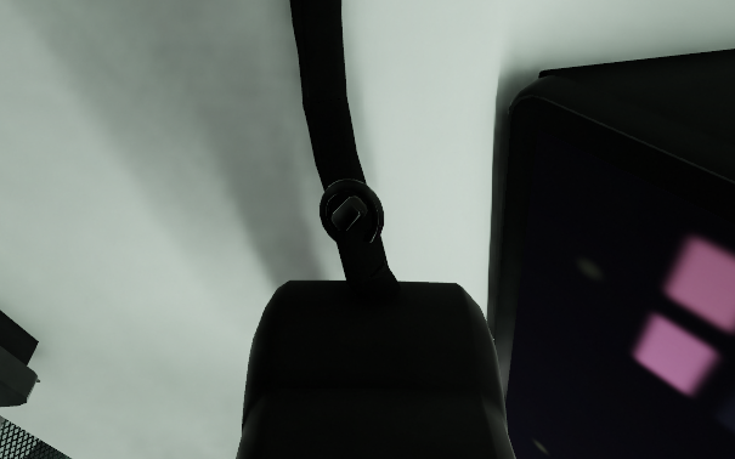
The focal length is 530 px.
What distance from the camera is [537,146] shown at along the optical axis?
0.127 metres

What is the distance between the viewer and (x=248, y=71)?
0.129 m

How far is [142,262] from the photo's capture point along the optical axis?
0.186 metres

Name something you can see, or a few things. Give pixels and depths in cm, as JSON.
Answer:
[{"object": "black tape measure", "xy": [431, 394], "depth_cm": 7.8}]

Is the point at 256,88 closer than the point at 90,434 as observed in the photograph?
Yes

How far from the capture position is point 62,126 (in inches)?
5.61

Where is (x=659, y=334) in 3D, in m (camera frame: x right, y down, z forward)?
(0.073, 0.026, 0.132)

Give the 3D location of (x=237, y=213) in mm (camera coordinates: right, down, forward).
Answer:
(-41, -5, 167)

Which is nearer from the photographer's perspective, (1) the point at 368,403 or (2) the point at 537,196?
(1) the point at 368,403

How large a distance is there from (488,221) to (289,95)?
0.075 m

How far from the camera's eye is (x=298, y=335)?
0.082 metres

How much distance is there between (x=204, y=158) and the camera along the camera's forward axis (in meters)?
0.150

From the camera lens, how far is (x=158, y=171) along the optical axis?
0.154 m

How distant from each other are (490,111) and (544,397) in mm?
122

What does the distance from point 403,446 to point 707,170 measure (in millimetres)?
75

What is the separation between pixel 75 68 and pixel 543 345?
16.1 centimetres

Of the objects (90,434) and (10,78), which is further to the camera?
(90,434)

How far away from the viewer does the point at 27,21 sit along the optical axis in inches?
4.74
